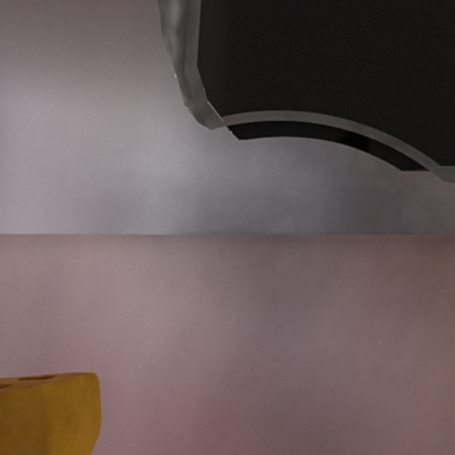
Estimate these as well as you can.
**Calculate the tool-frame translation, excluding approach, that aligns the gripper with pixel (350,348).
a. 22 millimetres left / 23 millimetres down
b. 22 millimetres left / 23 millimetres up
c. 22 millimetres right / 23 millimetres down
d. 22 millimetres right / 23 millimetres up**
c.

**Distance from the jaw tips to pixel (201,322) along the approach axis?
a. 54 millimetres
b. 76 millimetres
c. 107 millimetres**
b.

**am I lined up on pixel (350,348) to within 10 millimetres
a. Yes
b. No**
b.

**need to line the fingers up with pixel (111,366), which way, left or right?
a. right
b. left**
b.

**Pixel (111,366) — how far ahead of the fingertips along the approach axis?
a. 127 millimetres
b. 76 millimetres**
b.

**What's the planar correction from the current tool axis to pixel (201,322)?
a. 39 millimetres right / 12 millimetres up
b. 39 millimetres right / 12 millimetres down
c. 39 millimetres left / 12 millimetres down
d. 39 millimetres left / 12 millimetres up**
c.

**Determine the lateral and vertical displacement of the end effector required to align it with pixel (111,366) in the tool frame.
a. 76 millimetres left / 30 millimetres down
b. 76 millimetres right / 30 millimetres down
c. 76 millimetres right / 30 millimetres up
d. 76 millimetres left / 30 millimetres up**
a.

